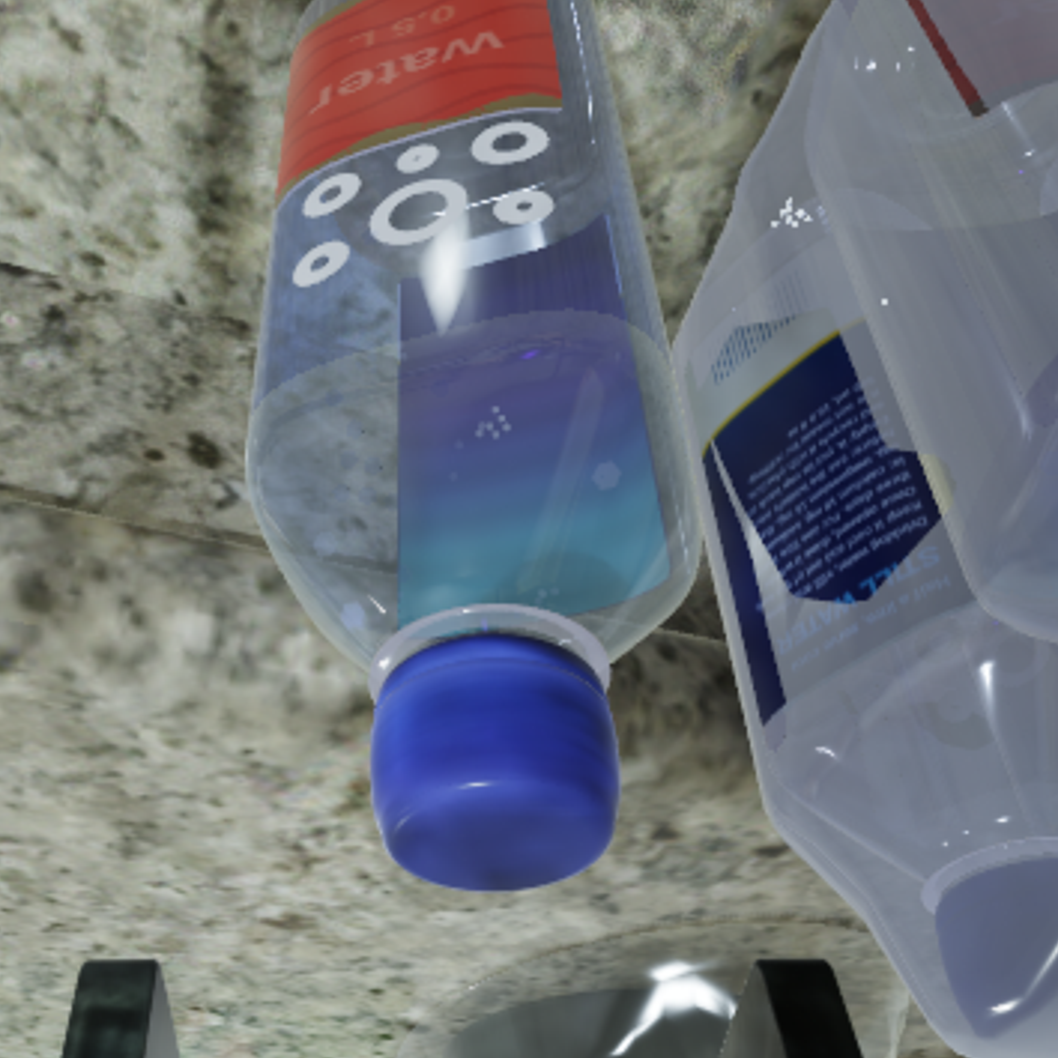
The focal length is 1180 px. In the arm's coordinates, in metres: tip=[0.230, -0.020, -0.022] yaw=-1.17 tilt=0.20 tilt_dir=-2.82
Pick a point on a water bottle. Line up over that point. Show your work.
Water bottle: at (545, 390)
Spot straight below the gripper: (444, 806)
Gap right in the picture: about 0.013 m
Gap up in the picture: about 0.021 m
Picture right, in the arm's axes = (cos(yaw), sin(yaw)) = (cos(-1.17), sin(-1.17)) = (0.390, -0.921)
Picture up, in the arm's axes = (-sin(yaw), cos(yaw)) = (0.921, 0.390)
Move = gap right * picture right + gap up * picture up = 0.013 * (0.390, -0.921) + 0.021 * (0.921, 0.390) = (0.024, -0.004) m
Target = tip + move = (0.230, -0.020) + (0.024, -0.004) = (0.254, -0.024) m
Distance to move = sqrt(0.024^2 + (-0.004)^2) = 0.024 m
Already lined up (within 0.02 m)? 0.024 >= 0.02, so no
